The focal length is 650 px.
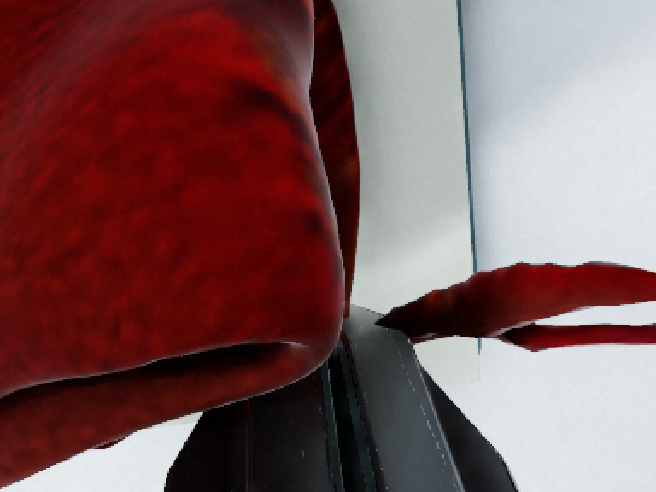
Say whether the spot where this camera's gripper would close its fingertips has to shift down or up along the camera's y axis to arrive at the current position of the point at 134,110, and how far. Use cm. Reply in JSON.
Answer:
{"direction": "up", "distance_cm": 2.1}

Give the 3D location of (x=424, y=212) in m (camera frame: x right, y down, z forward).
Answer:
(0.016, -0.006, 0.109)

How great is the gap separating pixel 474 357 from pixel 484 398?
19mm

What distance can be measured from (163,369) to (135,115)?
0.024 meters

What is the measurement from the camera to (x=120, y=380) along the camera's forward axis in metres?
0.061

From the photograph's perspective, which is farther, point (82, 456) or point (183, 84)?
point (82, 456)

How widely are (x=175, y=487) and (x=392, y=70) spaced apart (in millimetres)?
69

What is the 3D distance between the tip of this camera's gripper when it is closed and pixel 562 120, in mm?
57

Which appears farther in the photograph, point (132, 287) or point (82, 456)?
point (82, 456)

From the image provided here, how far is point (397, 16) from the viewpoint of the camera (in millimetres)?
100

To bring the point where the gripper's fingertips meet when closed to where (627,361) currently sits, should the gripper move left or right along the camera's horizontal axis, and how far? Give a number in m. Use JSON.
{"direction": "right", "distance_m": 0.063}

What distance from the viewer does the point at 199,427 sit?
6.8 centimetres

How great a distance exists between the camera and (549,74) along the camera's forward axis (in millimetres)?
115

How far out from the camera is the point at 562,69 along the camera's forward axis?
115 mm

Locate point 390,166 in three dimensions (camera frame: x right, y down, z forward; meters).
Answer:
(0.010, -0.013, 0.106)

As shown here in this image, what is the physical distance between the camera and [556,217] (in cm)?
12.2

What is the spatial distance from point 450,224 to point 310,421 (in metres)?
0.058

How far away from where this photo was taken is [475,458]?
6.6 centimetres

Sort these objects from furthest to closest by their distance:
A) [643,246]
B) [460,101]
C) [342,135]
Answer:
[643,246]
[460,101]
[342,135]

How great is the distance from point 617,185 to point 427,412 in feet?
0.258

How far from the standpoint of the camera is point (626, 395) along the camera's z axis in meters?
0.134

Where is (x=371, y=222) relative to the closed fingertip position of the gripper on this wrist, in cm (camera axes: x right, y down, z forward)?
(1.0, -1.4, 0.5)

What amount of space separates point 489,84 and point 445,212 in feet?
0.081

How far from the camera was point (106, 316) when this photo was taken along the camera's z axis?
50 millimetres

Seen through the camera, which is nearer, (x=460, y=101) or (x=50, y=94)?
(x=50, y=94)

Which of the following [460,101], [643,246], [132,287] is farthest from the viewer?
[643,246]

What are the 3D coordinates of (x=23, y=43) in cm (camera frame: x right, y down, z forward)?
(-2.9, -1.9, 6.1)
